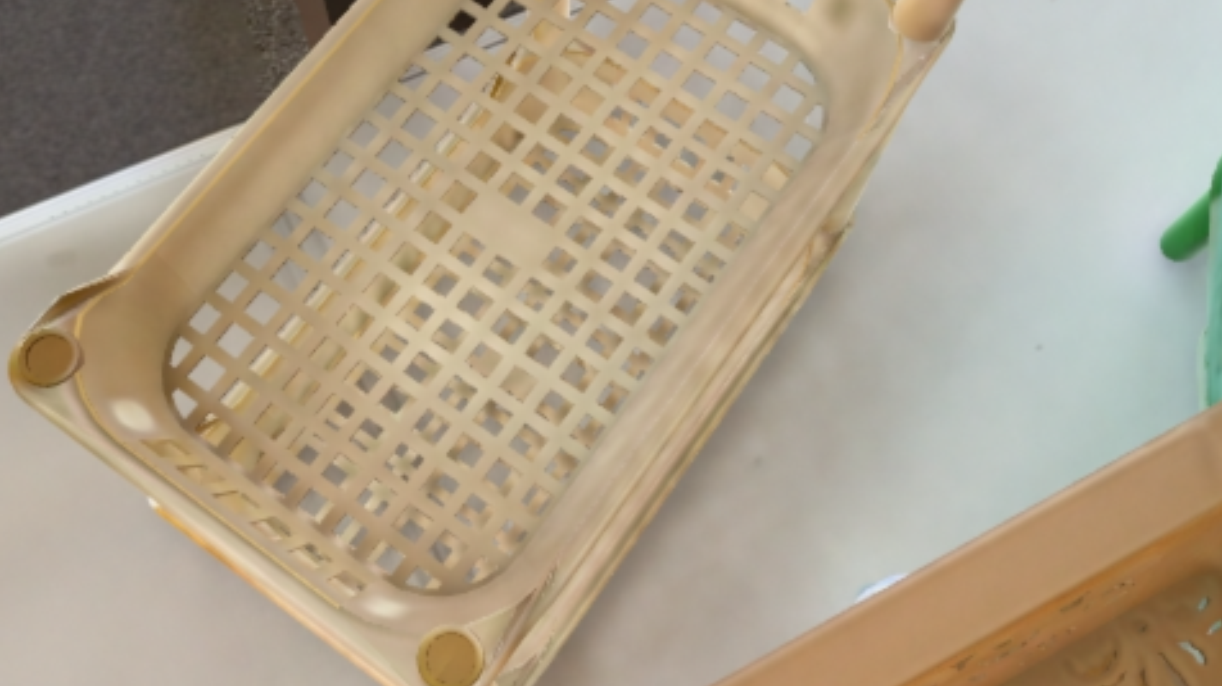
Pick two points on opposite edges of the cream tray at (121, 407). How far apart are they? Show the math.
Real span ≈ 17.6 cm
Opposite edges: (301, 61), (714, 377)
Span in pixels = √((714 - 301)² + (377 - 61)²) = 520 px
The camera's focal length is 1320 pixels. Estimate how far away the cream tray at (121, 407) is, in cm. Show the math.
Distance from the camera = focal length × real span / span in pixels = 1320 × 17.6 / 520 = 44.7 cm
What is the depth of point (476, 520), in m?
0.570
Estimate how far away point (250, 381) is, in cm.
43.5
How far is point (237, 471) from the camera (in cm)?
42.5
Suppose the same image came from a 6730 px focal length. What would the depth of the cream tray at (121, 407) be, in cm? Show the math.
Distance from the camera = focal length × real span / span in pixels = 6730 × 17.6 / 520 = 227.8 cm
